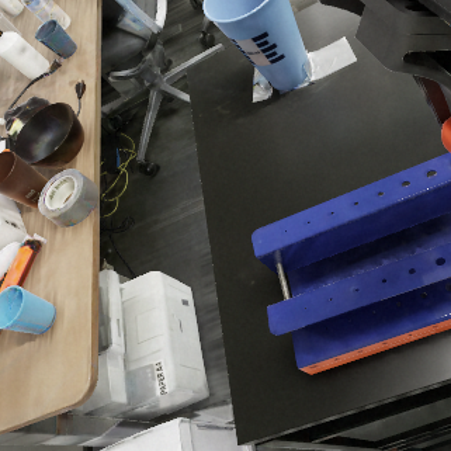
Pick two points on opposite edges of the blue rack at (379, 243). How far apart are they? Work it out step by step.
Real size ≈ 13.1 cm
Edges: (361, 187), (411, 341)
Apparent size = √((411 − 361)² + (341 − 187)²) = 162 px
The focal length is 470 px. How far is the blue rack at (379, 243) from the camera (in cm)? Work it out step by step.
Depth = focal length × real size / apparent size = 470 × 13.1 / 162 = 38.0 cm
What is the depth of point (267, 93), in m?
0.60
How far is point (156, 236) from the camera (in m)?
1.86
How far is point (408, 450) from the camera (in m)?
0.99
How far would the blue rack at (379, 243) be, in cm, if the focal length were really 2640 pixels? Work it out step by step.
Depth = focal length × real size / apparent size = 2640 × 13.1 / 162 = 213.5 cm
